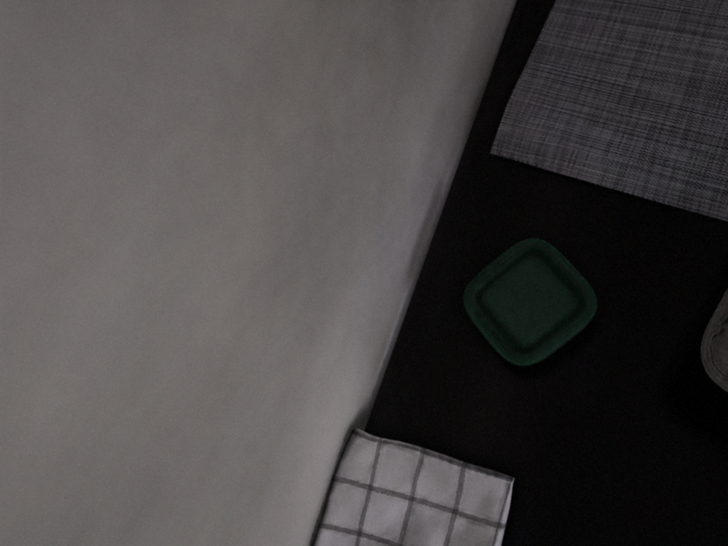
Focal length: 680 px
Input: Let me know the depth of pixel (512, 359).
Output: approximately 54.8 centimeters
Input: Let me know the depth of pixel (464, 423).
Output: approximately 58.1 centimeters
Input: Let me know the depth of pixel (608, 486).
Output: approximately 53.6 centimeters
Input: Let me know the depth of pixel (459, 367).
Output: approximately 59.6 centimeters
Input: Let me know the depth of pixel (499, 451).
Output: approximately 56.6 centimeters
